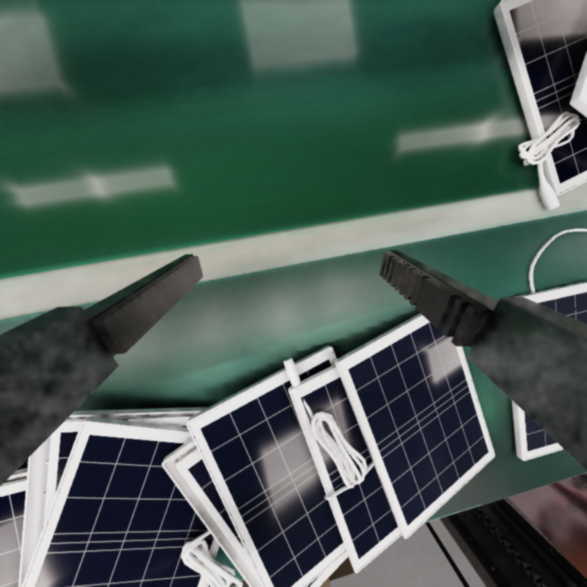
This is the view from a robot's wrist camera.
Q1. How far back from the lens is pixel column 564, row 55?
A1. 8.7 inches

Q2. Camera-to-pixel column 528, row 21 range?
A2. 8.4 inches

Q3. Find the depth of pixel column 348, row 546.
A3. 8.1 inches

Q4. How far into the scene is pixel column 50, row 25, counting from the camera?
A4. 7.1 inches

Q5. What distance separates pixel column 332, row 165 from the camera?
A5. 8.5 inches

Q6. What's the 3D distance pixel column 332, row 165 to pixel column 158, row 254?
A6. 8.4 inches

